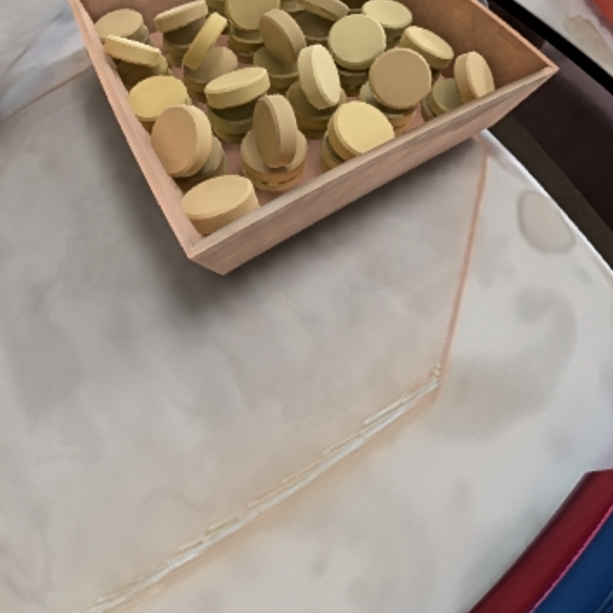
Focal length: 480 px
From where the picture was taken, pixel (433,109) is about 266 millimeters away.
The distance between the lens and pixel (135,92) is 237 millimeters.
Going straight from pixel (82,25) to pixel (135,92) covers 56 millimeters.
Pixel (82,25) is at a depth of 221 millimeters.
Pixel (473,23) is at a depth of 253 millimeters.
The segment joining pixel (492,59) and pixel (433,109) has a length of 54 millimeters.
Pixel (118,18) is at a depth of 261 millimeters.
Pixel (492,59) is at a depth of 256 millimeters.
